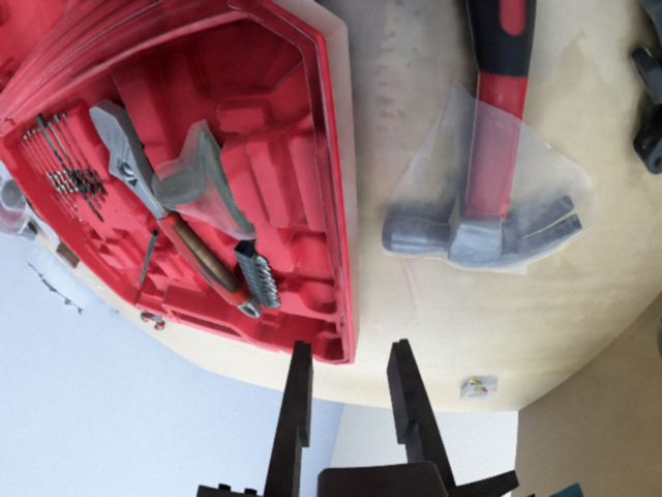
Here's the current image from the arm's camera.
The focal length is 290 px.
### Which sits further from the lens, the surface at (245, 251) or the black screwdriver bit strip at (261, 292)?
the black screwdriver bit strip at (261, 292)

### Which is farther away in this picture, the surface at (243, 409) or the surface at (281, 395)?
the surface at (281, 395)

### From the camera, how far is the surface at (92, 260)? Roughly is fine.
0.25 m

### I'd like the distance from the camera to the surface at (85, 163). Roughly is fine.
0.14 m

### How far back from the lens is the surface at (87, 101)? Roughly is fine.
0.11 m

